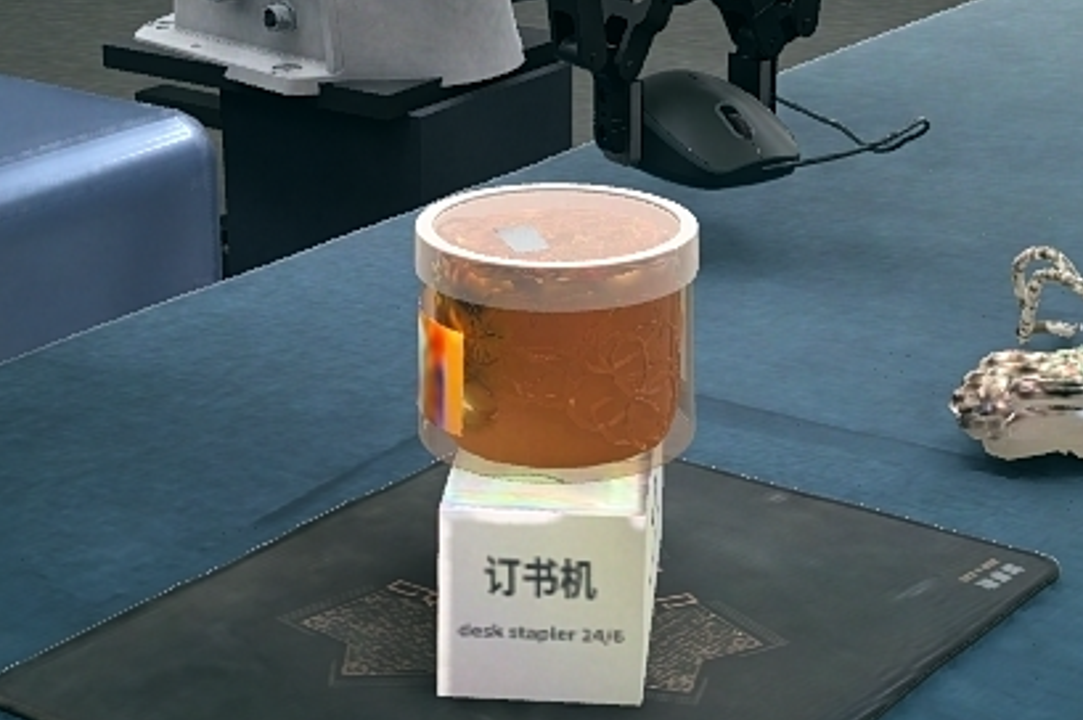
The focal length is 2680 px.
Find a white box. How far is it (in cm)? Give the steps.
Pixel: (525, 594)
Edge pixels: (549, 484), (549, 700)
Size in the image = 700 - 484 = 216 px
Actual size ~ 6.3 cm
Distance from the camera = focal length * actual size / size in the image = 2680 * 6.3 / 216 = 78.2 cm
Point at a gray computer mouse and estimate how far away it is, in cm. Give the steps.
Pixel: (689, 144)
Edge pixels: (643, 125), (794, 138)
Size in the image = sqrt((794 - 643)**2 + (138 - 125)**2) = 152 px
Actual size ~ 6.5 cm
Distance from the camera = focal length * actual size / size in the image = 2680 * 6.5 / 152 = 114.6 cm
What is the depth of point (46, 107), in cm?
135.2
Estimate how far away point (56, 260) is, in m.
1.282
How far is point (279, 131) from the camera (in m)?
1.462
